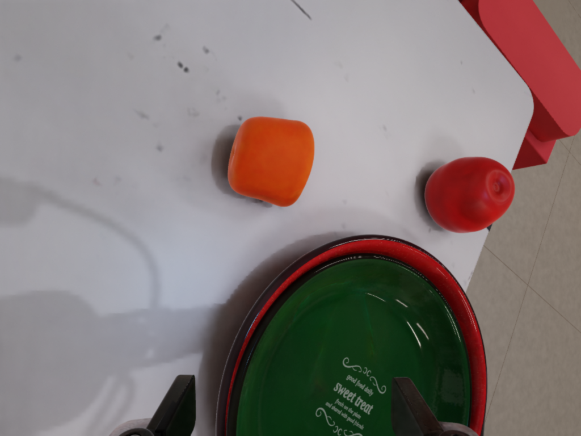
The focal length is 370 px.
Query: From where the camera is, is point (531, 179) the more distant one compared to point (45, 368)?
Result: yes
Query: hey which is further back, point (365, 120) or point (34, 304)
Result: point (365, 120)
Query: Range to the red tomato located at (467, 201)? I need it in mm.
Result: 326 mm
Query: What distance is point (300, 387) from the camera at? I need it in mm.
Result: 283 mm
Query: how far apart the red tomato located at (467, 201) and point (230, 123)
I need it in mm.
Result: 213 mm
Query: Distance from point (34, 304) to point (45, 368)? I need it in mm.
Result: 39 mm
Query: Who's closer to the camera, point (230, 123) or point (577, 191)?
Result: point (230, 123)
